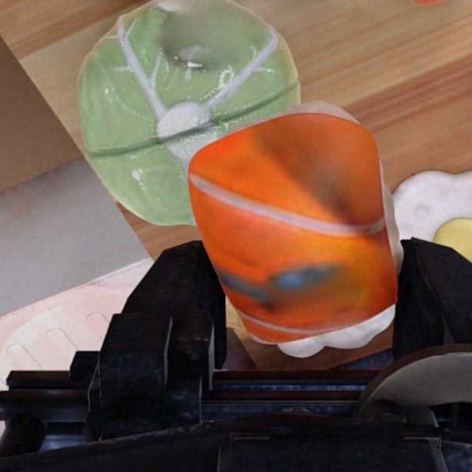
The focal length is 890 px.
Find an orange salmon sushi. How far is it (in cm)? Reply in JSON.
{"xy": [340, 253], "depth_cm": 14.6}
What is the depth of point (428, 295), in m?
0.15
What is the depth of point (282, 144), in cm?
13.9
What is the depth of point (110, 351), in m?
0.13
